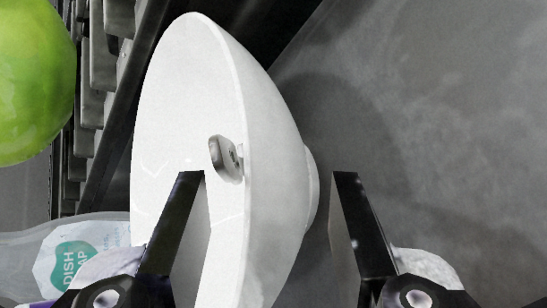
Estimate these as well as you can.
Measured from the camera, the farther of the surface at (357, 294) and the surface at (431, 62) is the surface at (431, 62).
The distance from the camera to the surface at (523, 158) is 123mm.
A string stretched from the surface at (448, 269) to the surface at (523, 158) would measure 73mm.
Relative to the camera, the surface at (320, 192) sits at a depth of 211mm.
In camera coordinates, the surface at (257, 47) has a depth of 257mm.
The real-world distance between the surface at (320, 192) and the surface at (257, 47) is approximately 110mm.
